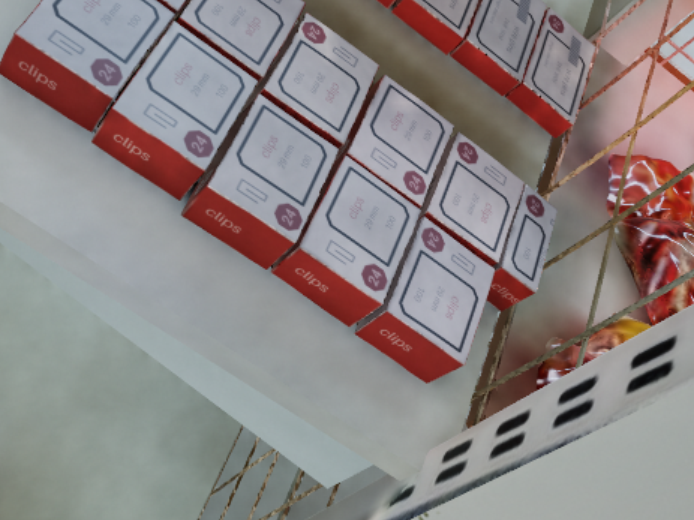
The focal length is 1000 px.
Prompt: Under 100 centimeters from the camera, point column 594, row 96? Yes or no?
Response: Yes.

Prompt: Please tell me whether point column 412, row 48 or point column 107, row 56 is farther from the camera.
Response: point column 412, row 48

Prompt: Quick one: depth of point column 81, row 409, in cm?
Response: 62.9

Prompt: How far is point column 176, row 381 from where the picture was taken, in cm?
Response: 66.8

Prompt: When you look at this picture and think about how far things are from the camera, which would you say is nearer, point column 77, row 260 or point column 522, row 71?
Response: point column 77, row 260

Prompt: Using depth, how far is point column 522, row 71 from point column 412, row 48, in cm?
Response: 5.8

